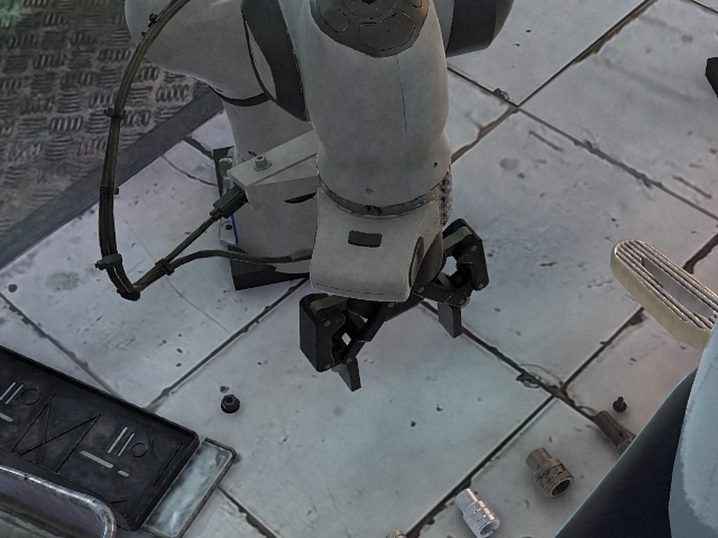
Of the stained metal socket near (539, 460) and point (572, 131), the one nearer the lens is the stained metal socket near (539, 460).
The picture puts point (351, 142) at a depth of 2.5 ft.
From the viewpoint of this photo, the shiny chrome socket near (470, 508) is 3.8 ft away.
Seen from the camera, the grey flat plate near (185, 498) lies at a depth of 4.0 ft.
